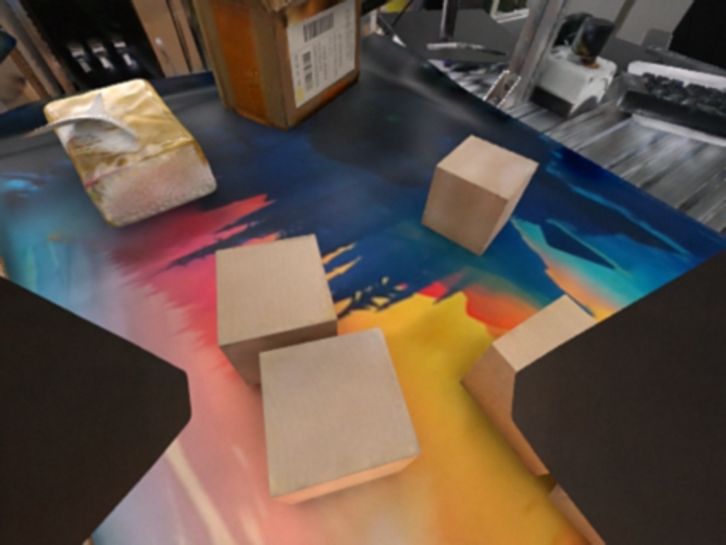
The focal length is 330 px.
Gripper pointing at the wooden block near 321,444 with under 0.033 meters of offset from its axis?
no
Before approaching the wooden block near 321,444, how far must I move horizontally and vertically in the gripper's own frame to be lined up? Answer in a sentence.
To center the wooden block near 321,444 on the tool axis, the gripper moves 0.014 meters to the left and 0.050 meters down.
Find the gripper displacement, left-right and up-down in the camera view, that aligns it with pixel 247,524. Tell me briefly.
Roughly 0.054 meters to the left and 0.110 meters down.
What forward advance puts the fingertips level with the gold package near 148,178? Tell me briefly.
Roughly 0.197 meters.
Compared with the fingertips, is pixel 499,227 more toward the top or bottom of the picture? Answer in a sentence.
Pixel 499,227 is nearer the top of the picture than the fingertips.
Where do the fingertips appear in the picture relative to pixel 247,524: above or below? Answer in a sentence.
The fingertips appear above pixel 247,524 in the picture.
